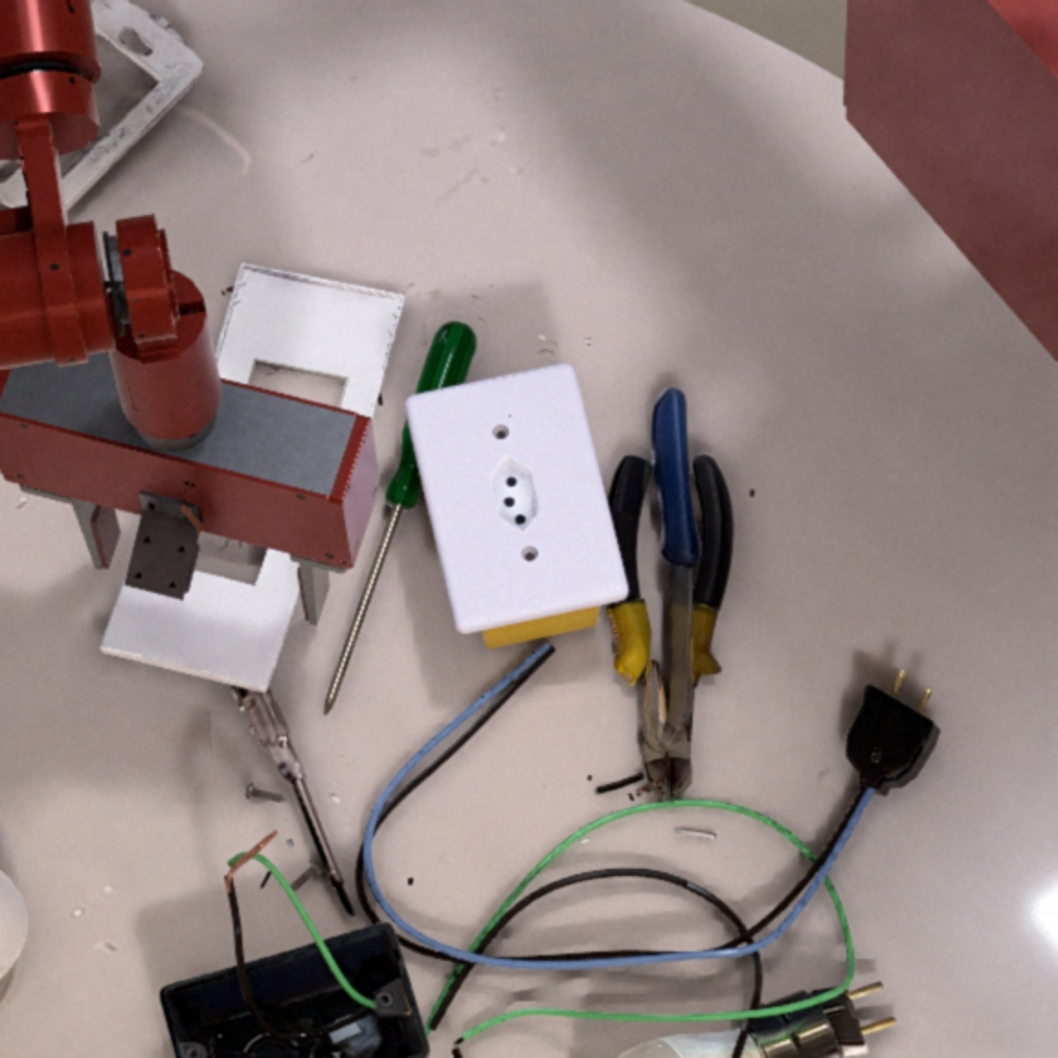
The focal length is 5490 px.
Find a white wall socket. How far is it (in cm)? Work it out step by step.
Location: (542, 526)
Opposite edges: (488, 378), (547, 635)
Size in the image = sqrt((547 - 488)**2 + (635 - 378)**2) = 264 px
True size ~ 12.0 cm
Depth = focal length * true size / size in the image = 5490 * 12.0 / 264 = 249.5 cm
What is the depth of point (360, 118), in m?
2.633
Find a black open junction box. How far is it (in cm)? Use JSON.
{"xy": [219, 1018], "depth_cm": 244.7}
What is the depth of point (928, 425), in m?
2.550
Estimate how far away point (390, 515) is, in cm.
253.8
